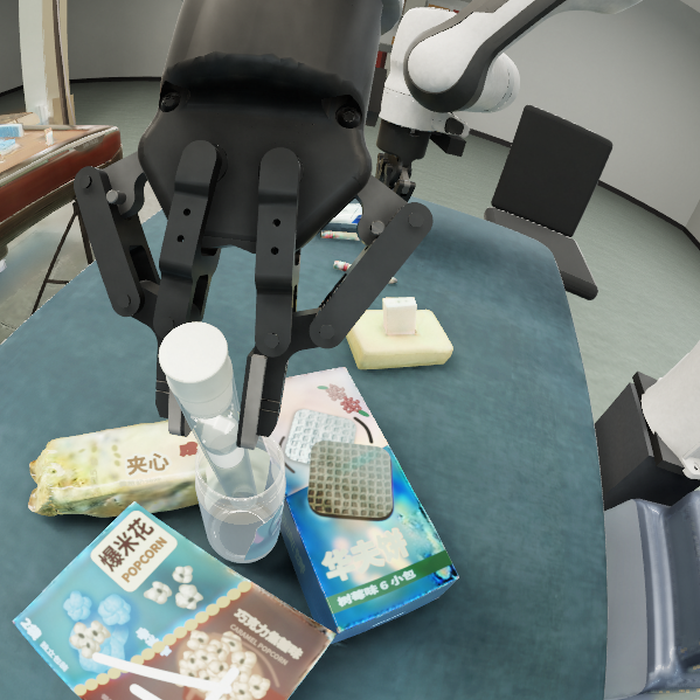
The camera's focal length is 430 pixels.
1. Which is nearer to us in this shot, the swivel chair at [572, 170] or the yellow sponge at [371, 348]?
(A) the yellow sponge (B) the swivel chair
(A)
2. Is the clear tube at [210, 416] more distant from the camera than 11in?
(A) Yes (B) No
(B)
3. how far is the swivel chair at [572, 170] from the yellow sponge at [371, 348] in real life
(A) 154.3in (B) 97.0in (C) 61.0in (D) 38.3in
(C)
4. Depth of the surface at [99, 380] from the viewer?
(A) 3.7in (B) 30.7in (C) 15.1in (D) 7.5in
(C)
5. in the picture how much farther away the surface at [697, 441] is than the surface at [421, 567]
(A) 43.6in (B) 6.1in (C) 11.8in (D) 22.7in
(B)
